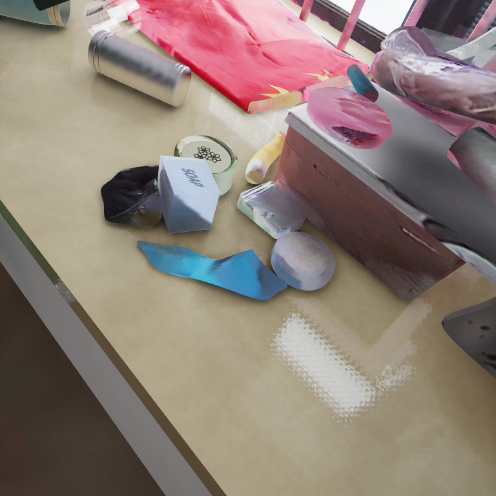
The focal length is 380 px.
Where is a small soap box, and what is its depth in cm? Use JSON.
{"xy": [176, 179], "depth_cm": 42.9}
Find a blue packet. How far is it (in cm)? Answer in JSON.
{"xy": [237, 268], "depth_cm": 40.6}
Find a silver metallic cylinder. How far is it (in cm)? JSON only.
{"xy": [112, 57], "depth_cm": 59.0}
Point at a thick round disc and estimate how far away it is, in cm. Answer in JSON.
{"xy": [298, 258], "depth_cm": 46.4}
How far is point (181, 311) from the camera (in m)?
0.400
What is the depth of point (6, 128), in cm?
50.4
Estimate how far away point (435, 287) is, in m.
0.519
